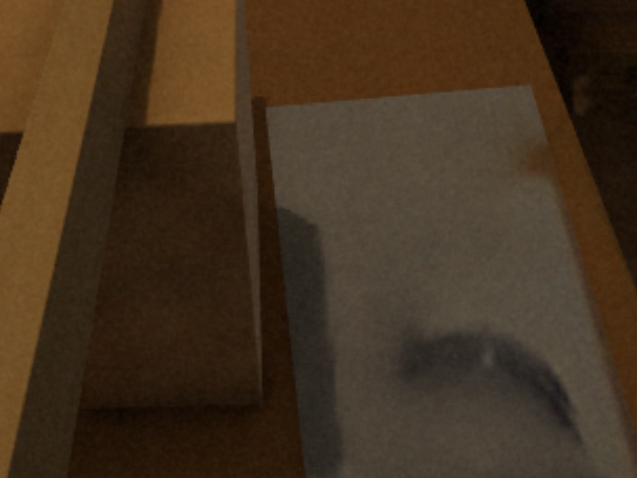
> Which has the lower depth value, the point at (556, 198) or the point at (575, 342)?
That would be the point at (575, 342).
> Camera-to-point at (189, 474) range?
9.3 inches.
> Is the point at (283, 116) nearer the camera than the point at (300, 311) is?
Nope
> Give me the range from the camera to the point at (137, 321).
Approximately 7.9 inches.
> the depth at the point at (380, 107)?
Around 13.8 inches.
